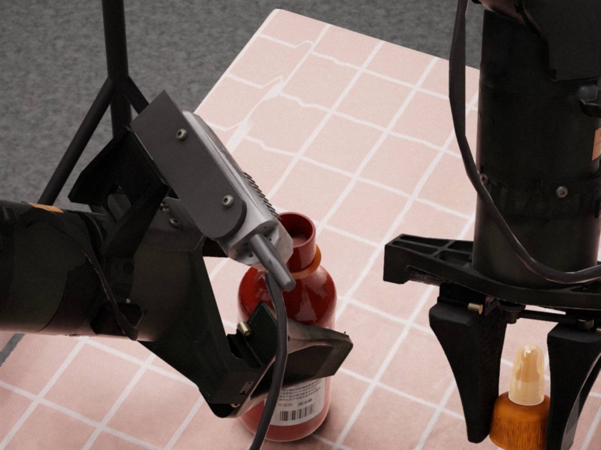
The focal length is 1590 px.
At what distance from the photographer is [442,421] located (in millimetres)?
856

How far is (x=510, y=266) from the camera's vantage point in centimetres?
71.2

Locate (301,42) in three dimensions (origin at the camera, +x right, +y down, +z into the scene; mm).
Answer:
(1, -123, 1076)

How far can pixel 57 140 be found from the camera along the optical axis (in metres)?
2.097

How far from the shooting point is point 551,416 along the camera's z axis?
74.1cm

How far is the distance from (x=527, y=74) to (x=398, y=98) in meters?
0.358

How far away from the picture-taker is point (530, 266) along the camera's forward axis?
25.54 inches

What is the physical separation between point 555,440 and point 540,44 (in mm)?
192

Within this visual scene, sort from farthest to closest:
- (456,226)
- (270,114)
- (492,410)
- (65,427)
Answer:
(270,114)
(456,226)
(65,427)
(492,410)

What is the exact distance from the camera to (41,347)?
2.907 feet

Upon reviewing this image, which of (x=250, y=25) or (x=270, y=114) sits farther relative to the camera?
(x=250, y=25)

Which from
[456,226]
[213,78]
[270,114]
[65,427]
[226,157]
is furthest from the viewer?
[213,78]

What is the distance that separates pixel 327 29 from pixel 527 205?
1.359ft

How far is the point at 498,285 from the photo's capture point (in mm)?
716

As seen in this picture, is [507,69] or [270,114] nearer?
[507,69]

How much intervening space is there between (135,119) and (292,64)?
372mm

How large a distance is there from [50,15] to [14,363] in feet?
4.809

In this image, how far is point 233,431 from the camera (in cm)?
84.7

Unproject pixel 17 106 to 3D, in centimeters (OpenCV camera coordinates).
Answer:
(-38.2, -16.0, 214.2)

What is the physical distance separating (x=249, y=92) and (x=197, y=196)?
1.258 feet

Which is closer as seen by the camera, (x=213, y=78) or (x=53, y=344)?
(x=53, y=344)

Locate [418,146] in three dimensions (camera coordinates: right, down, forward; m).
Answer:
(0.075, -0.050, 1.007)

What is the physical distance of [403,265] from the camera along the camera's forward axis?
760mm
